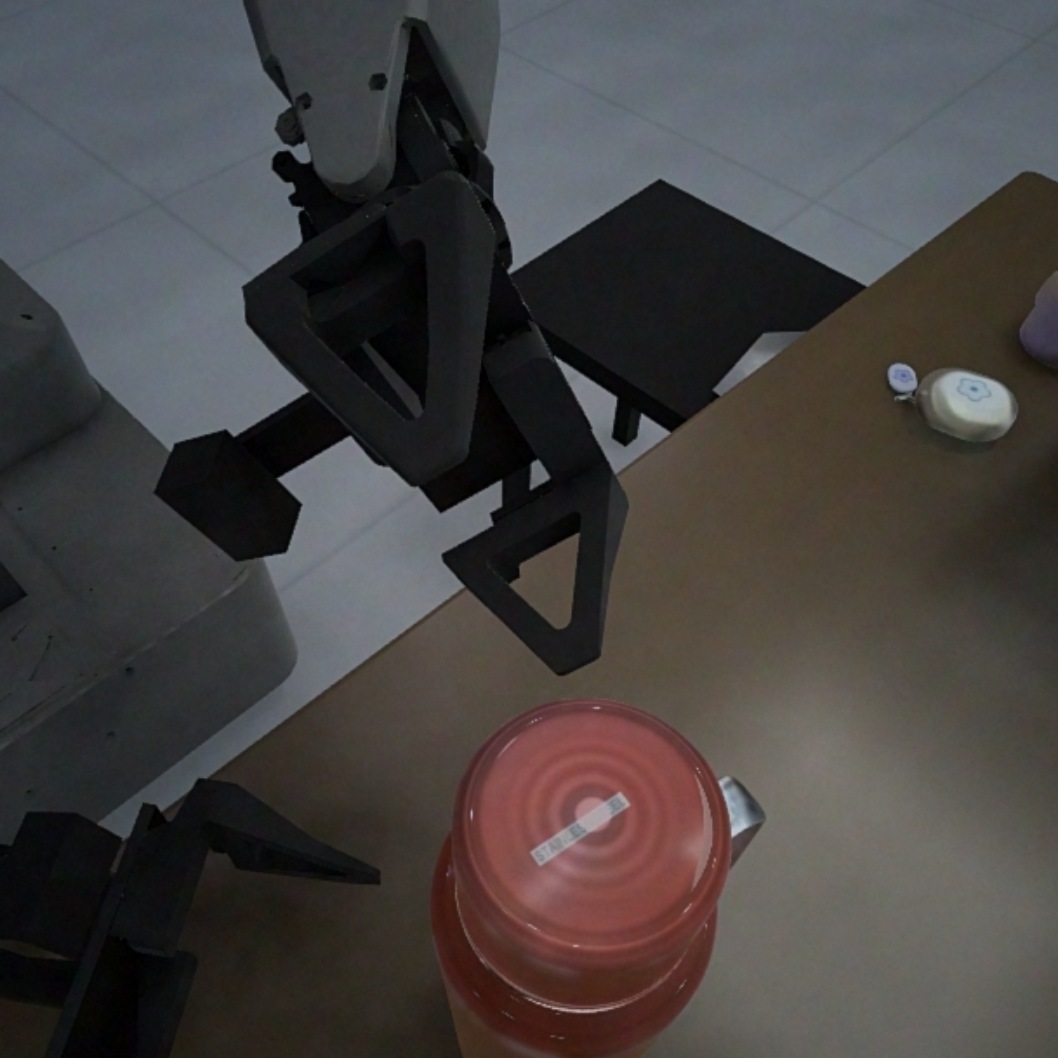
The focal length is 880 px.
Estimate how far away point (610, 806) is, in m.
0.191
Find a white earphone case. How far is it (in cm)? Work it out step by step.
Position in the image: (952, 391)
Endpoints: (889, 379), (1014, 420)
Span in pixels = sqrt((1014 - 889)^2 + (420 - 379)^2) = 132 px
Actual span: about 8.9 cm
Distance from the camera = focal length * actual span / span in pixels = 880 * 8.9 / 132 = 59.3 cm
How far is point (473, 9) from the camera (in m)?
0.366
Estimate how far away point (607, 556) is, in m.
0.283
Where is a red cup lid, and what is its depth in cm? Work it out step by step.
Position in the image: (595, 826)
Endpoints: (591, 698), (591, 1012)
Span in pixels = 1012 - 698 = 314 px
Actual span: about 7.3 cm
Distance from the camera = focal length * actual span / span in pixels = 880 * 7.3 / 314 = 20.5 cm
